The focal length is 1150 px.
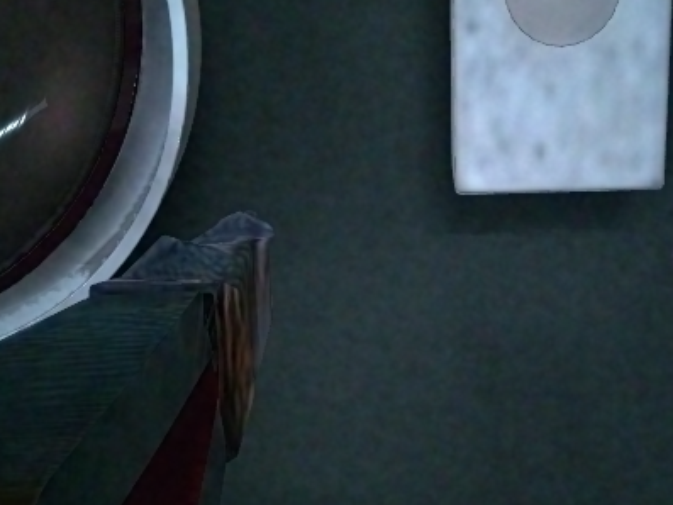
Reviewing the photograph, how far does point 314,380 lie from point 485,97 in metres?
0.073

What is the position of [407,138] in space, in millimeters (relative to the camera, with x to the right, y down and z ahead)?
(14, -22, 219)

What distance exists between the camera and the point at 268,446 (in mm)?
241

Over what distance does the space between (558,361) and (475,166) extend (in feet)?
0.175

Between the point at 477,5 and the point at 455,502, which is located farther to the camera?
the point at 455,502

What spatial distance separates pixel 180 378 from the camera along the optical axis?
0.112m

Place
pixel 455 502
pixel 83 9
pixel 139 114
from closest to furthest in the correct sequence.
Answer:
pixel 83 9, pixel 139 114, pixel 455 502

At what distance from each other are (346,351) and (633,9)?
89 millimetres

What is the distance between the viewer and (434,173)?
221mm

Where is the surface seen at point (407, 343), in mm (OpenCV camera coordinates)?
(14, 18, 232)

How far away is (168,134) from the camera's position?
0.618ft

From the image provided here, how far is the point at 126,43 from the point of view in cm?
18.4

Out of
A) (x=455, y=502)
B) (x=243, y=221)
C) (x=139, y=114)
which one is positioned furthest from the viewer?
(x=455, y=502)

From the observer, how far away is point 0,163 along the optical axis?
7.23 inches

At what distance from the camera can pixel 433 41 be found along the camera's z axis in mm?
214

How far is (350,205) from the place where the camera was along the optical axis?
0.224 metres

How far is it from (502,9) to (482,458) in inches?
3.80

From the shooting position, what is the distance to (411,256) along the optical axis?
0.743ft

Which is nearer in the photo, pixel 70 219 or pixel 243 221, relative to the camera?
pixel 243 221

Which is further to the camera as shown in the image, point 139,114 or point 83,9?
point 139,114

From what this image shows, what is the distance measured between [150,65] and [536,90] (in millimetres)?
70

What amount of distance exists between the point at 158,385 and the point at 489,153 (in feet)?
0.350

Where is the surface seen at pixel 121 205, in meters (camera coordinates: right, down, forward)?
(-0.039, -0.009, 0.213)
